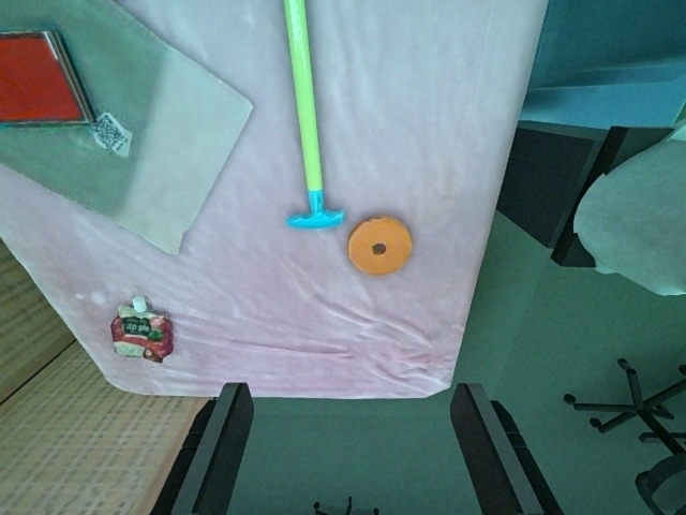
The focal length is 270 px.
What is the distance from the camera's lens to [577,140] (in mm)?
333

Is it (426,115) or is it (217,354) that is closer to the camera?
(426,115)

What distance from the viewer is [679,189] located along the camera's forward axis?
0.250 m

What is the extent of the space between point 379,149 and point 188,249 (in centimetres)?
30.6

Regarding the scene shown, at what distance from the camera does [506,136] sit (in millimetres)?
307

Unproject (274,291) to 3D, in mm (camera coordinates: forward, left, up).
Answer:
(431, 109, -54)

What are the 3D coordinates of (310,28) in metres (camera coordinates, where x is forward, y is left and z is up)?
(0.265, 0.032, 0.225)

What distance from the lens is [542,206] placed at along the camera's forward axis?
389 mm

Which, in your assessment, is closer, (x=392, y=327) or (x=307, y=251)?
(x=307, y=251)

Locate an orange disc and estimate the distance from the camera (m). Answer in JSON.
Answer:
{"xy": [366, 234], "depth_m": 0.359}

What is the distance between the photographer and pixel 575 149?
33.6cm

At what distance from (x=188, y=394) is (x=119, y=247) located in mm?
356

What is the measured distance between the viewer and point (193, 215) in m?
0.367

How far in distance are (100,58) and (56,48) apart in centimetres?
3.3

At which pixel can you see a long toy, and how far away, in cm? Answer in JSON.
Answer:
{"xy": [299, 46], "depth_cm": 25.5}

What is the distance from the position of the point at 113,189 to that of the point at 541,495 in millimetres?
463

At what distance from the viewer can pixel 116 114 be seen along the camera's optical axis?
29.8 centimetres

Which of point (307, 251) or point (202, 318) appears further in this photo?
point (202, 318)

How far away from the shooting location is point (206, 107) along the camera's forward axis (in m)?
0.299
